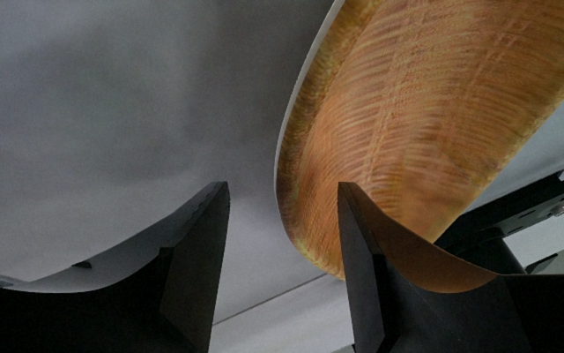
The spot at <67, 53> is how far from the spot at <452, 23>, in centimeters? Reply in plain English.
The distance from the spot at <452, 23> to the spot at <67, 53> is 11.5 cm.
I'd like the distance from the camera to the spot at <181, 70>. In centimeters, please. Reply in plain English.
Looking through the camera, the spot at <181, 70> is about 12.0 cm away.
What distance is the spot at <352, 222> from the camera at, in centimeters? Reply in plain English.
The range from the camera to the spot at <352, 222> is 11.5 cm.
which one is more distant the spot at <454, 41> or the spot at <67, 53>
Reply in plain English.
Of the two, the spot at <454, 41> and the spot at <67, 53>, the farther is the spot at <454, 41>.
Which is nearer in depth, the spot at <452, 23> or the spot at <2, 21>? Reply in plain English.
Of the spot at <2, 21> and the spot at <452, 23>, the one nearer the lens is the spot at <2, 21>.
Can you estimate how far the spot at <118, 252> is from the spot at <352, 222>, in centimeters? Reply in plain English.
The distance from the spot at <352, 222> to the spot at <118, 252> is 6.1 cm.
